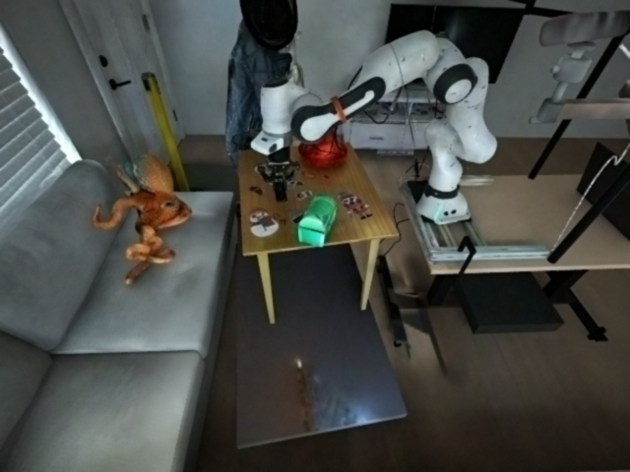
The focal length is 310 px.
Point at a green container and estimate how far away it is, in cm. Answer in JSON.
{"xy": [315, 220], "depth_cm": 89.9}
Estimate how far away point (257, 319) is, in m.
1.36
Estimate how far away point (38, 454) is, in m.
1.00
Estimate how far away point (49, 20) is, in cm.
152.4
